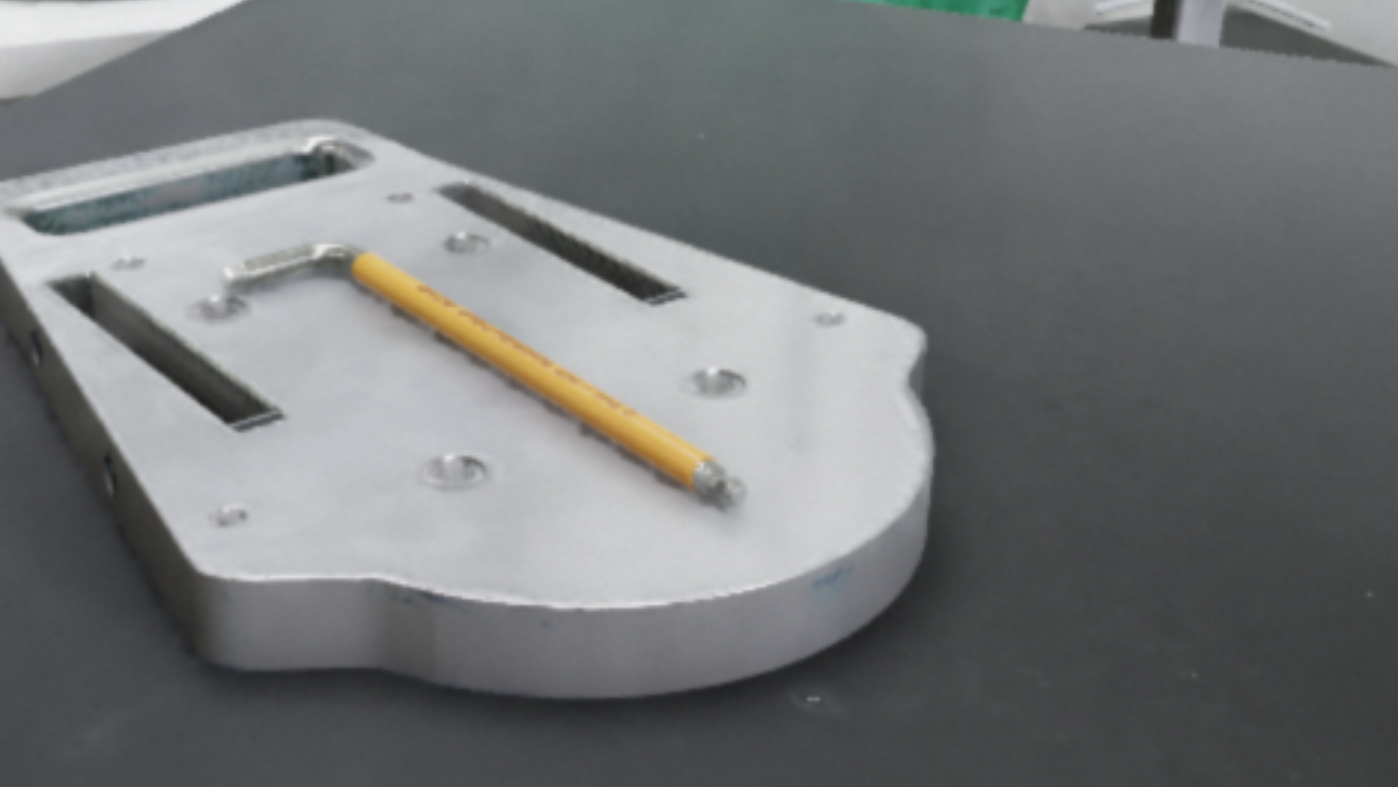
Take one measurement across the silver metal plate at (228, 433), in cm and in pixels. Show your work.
Actual size: about 20.5 cm
Edges: (30, 371), (932, 455)
Apparent size = sqrt((932 - 30)^2 + (455 - 371)^2) = 906 px
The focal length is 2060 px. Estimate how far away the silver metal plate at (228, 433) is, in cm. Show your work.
Depth = focal length * actual size / apparent size = 2060 * 20.5 / 906 = 46.6 cm
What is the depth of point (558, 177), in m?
0.64
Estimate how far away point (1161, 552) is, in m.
0.44
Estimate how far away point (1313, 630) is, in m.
0.41
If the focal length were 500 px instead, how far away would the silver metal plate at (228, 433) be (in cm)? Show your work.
Depth = focal length * actual size / apparent size = 500 * 20.5 / 906 = 11.3 cm
